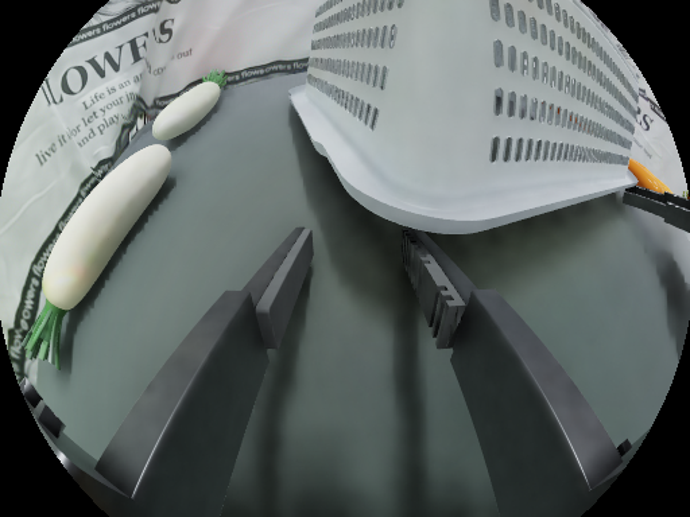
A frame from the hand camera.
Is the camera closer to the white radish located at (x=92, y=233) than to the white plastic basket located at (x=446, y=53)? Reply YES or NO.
NO
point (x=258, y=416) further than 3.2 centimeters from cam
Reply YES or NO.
YES
